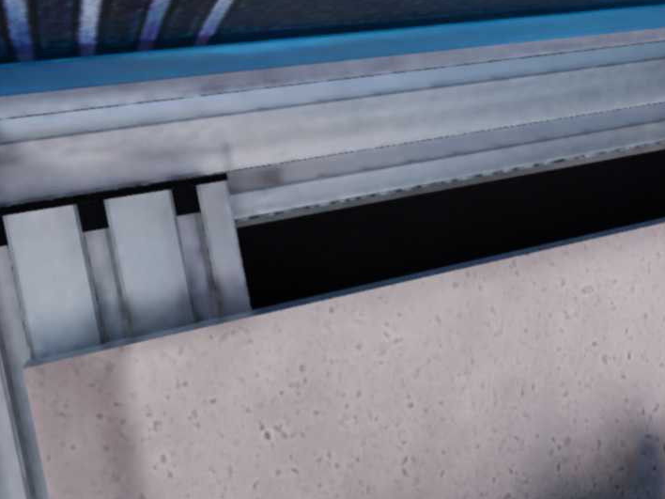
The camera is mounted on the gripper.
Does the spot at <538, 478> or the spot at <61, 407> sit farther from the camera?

The spot at <538, 478>, by depth.

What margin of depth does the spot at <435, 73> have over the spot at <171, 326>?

I'd say 7.6 centimetres.

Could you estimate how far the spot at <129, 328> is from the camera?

Depth: 22.9 centimetres.

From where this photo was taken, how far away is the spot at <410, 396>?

Estimated at 24.4 centimetres.

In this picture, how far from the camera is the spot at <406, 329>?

About 24.4 centimetres.

